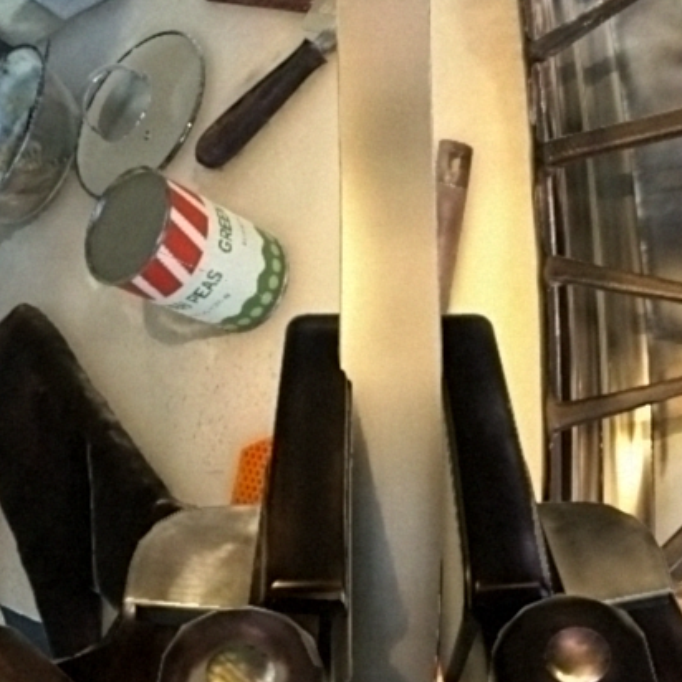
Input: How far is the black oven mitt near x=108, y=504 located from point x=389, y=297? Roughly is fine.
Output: 44 cm
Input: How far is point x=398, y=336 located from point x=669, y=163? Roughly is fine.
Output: 37 cm
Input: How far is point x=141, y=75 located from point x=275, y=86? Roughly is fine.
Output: 16 cm
